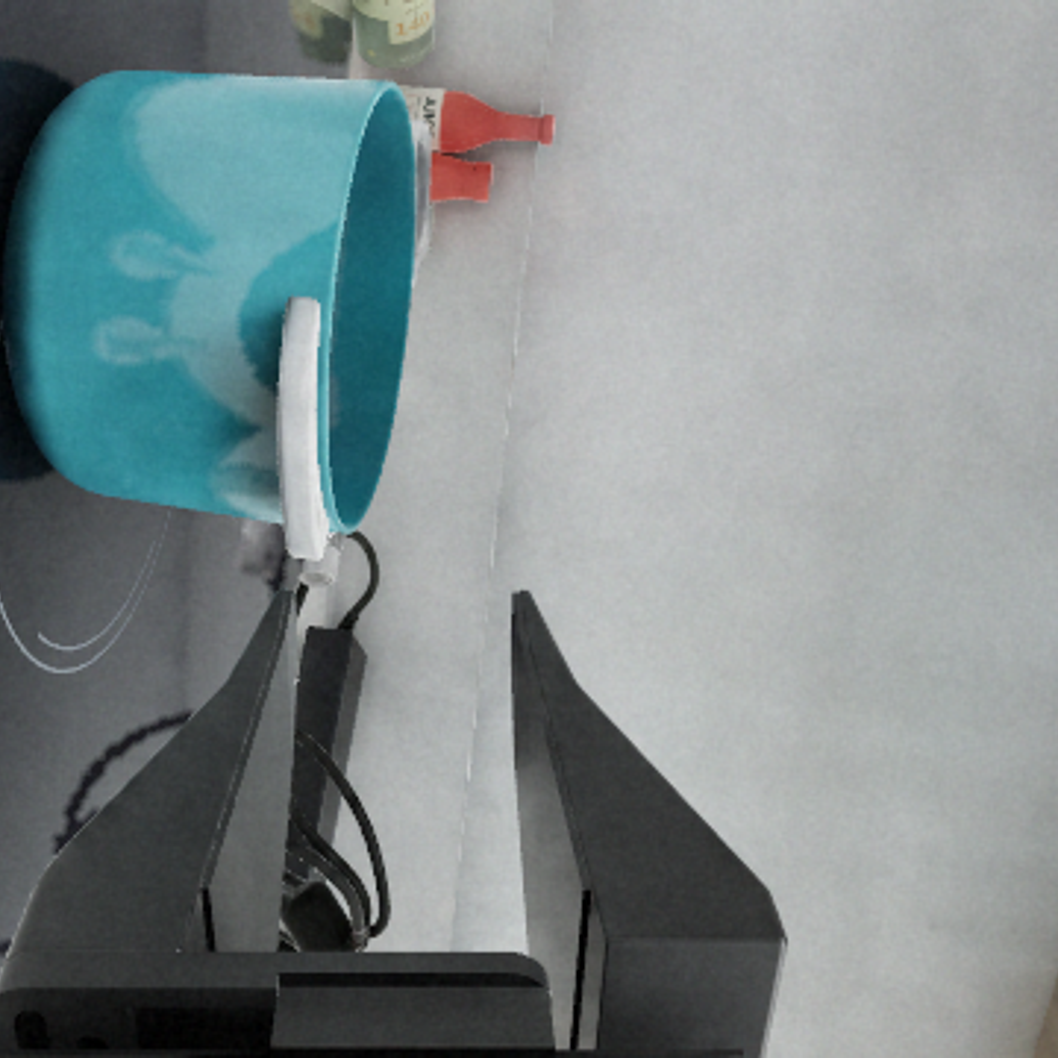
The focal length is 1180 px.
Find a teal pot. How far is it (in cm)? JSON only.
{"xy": [171, 377], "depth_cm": 26.1}
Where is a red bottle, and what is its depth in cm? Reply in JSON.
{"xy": [454, 119], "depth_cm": 61.6}
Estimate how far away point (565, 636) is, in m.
0.747
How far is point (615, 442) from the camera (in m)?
0.706
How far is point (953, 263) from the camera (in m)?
0.648
